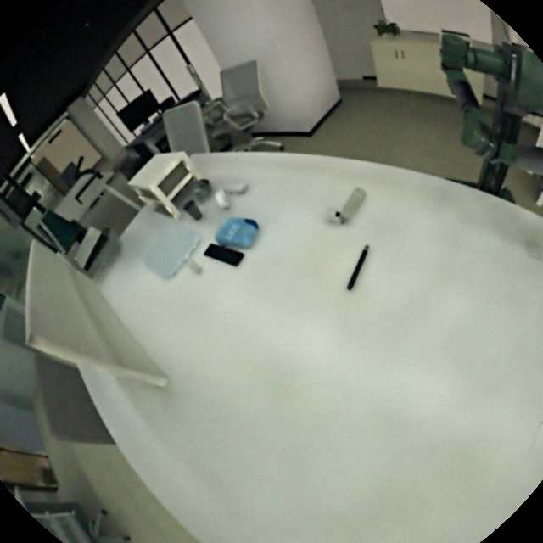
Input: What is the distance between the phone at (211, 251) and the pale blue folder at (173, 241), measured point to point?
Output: approx. 20.8 centimeters
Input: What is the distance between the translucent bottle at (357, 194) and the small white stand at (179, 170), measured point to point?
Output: approx. 67.4 centimeters
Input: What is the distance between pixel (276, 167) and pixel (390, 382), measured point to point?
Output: approx. 78.3 centimeters
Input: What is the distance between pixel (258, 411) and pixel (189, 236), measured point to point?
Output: approx. 60.2 centimeters
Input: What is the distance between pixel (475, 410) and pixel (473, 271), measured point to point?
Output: approx. 30.8 centimeters
